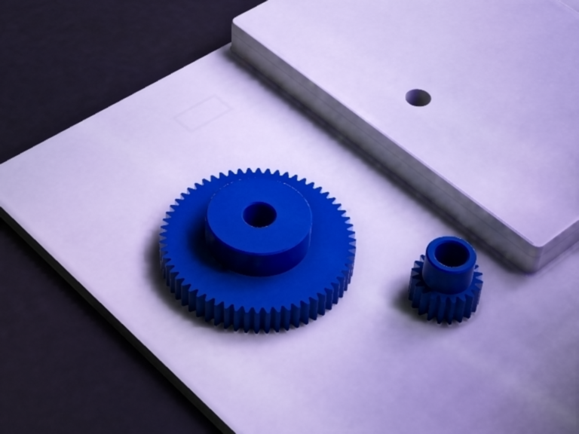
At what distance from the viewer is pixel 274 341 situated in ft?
1.374

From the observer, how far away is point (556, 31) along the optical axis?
0.509 meters

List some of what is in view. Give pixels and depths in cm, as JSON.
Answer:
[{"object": "small blue gear", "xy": [446, 286], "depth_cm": 41.9}]

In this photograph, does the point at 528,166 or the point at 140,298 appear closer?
the point at 140,298

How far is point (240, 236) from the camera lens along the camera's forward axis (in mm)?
421

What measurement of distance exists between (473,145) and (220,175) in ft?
0.284

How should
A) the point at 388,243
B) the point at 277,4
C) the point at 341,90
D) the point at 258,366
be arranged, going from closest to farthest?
the point at 258,366
the point at 388,243
the point at 341,90
the point at 277,4

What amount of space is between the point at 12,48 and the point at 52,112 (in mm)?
40

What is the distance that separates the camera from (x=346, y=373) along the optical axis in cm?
41.2

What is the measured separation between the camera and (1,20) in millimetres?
530

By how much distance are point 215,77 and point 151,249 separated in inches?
3.48

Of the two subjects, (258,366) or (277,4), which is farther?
(277,4)

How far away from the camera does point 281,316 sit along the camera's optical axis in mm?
419

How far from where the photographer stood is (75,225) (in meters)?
0.448

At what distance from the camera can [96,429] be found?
1.316 ft

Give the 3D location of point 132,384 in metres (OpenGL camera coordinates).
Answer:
(-0.047, -0.051, -0.413)

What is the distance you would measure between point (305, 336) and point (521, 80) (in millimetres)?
134

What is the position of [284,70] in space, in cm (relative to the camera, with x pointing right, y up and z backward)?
(-0.2, 5.3, -49.2)
